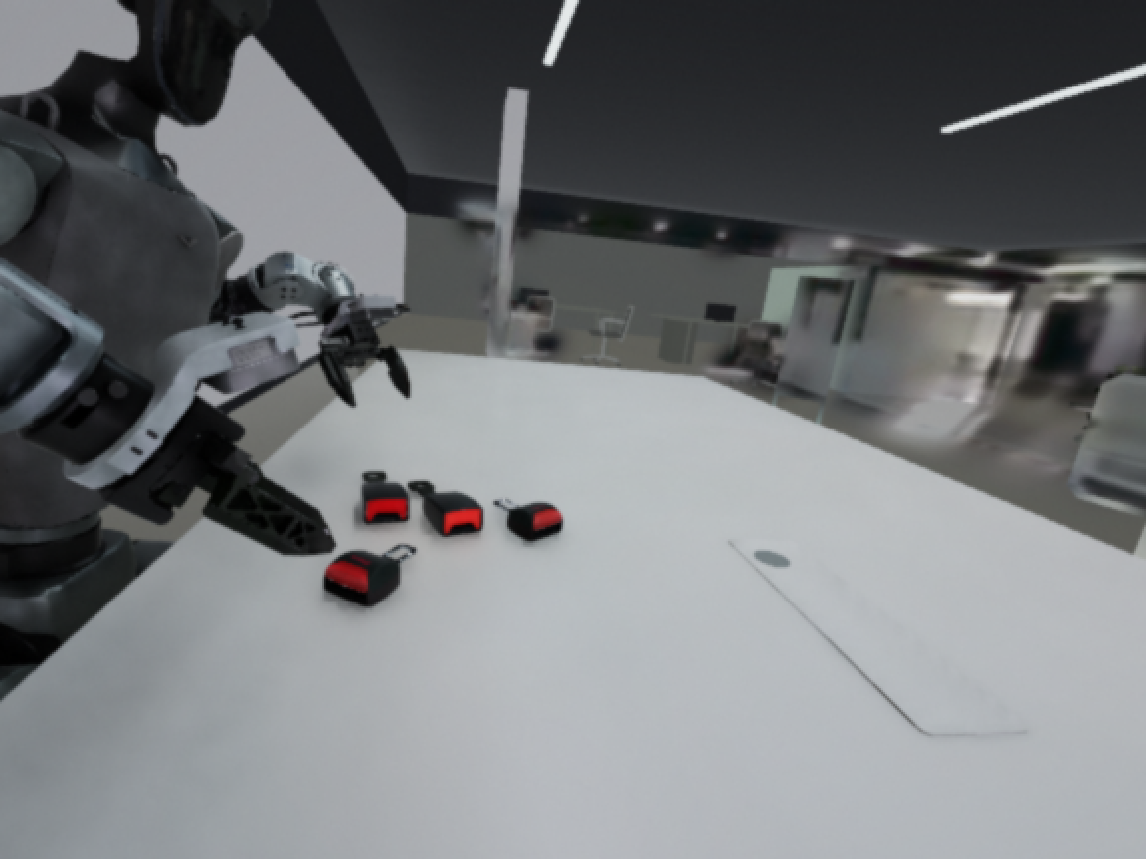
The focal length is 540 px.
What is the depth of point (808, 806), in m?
0.313
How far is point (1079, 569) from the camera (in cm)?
68.2
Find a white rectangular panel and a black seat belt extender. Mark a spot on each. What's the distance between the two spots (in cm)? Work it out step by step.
White rectangular panel: at (830, 597), depth ≈ 54.6 cm
Black seat belt extender: at (345, 581), depth ≈ 45.2 cm
Offset across the image ≈ 45.9 cm
Depth offset = 54.6 - 45.2 = 9.4 cm
Total distance = sqrt(offset across the image^2 + depth offset^2) = sqrt(45.9^2 + 9.4^2) = 46.9 cm
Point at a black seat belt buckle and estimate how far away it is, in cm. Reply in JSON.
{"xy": [454, 510], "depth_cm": 58.4}
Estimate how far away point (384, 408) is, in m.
1.116
